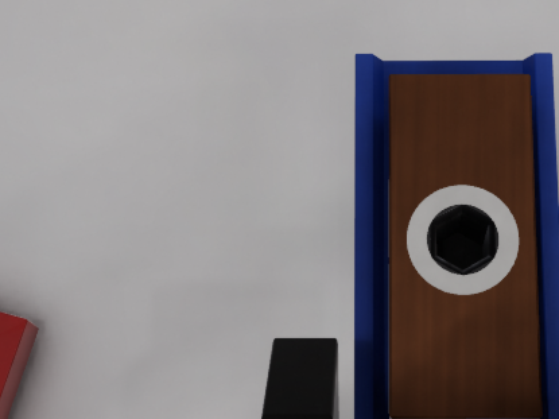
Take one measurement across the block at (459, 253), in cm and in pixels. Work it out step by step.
Real size ≈ 1.8 cm
Opposite edges: (389, 254), (537, 253)
Size in pixels = √((537 - 389)² + (254 - 253)²) = 148 px
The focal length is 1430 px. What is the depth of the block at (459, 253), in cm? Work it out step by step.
Depth = focal length · real size / size in pixels = 1430 · 1.8 / 148 = 17.4 cm
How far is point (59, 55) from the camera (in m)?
0.275
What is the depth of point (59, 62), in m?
0.275
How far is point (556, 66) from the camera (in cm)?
27.5
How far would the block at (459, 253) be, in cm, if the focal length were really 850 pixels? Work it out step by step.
Depth = focal length · real size / size in pixels = 850 · 1.8 / 148 = 10.3 cm
